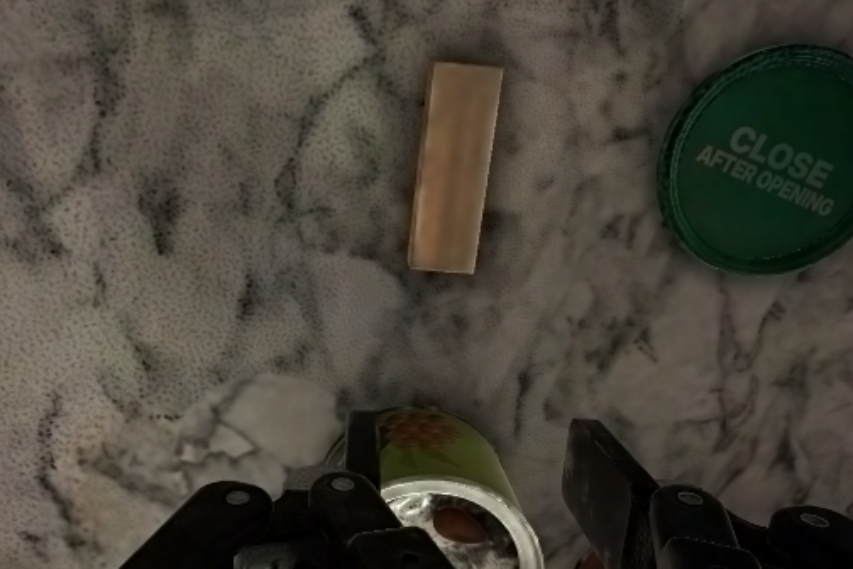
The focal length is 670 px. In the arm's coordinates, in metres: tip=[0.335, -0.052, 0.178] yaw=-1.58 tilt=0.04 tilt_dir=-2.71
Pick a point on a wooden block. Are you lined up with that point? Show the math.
Wooden block: pixel (471, 122)
Where the gripper would land: (417, 314)
Offset right in the picture: about 0.013 m
Offset up in the picture: about 0.077 m
Picture right, in the arm's axes = (cos(yaw), sin(yaw)) = (cos(-1.58), sin(-1.58)) = (-0.009, -1.000)
Picture up, in the arm's axes = (-sin(yaw), cos(yaw)) = (1.000, -0.009)
Move = offset right * picture right + offset up * picture up = 0.013 * (-0.009, -1.000) + 0.077 * (1.000, -0.009) = (0.077, -0.014) m
New position = tip + move = (0.335, -0.052) + (0.077, -0.014) = (0.412, -0.066) m
Length of the move = sqrt(0.077^2 + (-0.014)^2) = 0.078 m
Lined up (within 0.02 m)? 0.078 >= 0.02, so no
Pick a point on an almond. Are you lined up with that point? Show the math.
Almond: pixel (467, 527)
Where the gripper would land: (417, 314)
Offset right in the picture: about 0.020 m
Offset up in the picture: about -0.072 m
Picture right, in the arm's axes = (cos(yaw), sin(yaw)) = (cos(-1.58), sin(-1.58)) = (-0.009, -1.000)
Picture up, in the arm's axes = (-sin(yaw), cos(yaw)) = (1.000, -0.009)
Move = offset right * picture right + offset up * picture up = 0.020 * (-0.009, -1.000) + (-0.072) * (1.000, -0.009) = (-0.072, -0.019) m
New position = tip + move = (0.335, -0.052) + (-0.072, -0.019) = (0.263, -0.071) m
Length of the move = sqrt((-0.072)^2 + (-0.019)^2) = 0.074 m
Lined up (within 0.02 m)? 0.074 >= 0.02, so no
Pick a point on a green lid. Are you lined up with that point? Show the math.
Green lid: pixel (769, 160)
Where the gripper would land: (417, 314)
Offset right in the picture: about 0.130 m
Offset up in the picture: about 0.067 m
Picture right, in the arm's axes = (cos(yaw), sin(yaw)) = (cos(-1.58), sin(-1.58)) = (-0.009, -1.000)
Picture up, in the arm's axes = (-sin(yaw), cos(yaw)) = (1.000, -0.009)
Move = offset right * picture right + offset up * picture up = 0.130 * (-0.009, -1.000) + 0.067 * (1.000, -0.009) = (0.066, -0.131) m
New position = tip + move = (0.335, -0.052) + (0.066, -0.131) = (0.401, -0.183) m
Length of the move = sqrt(0.066^2 + (-0.131)^2) = 0.147 m
Lined up (within 0.02 m)? 0.147 >= 0.02, so no
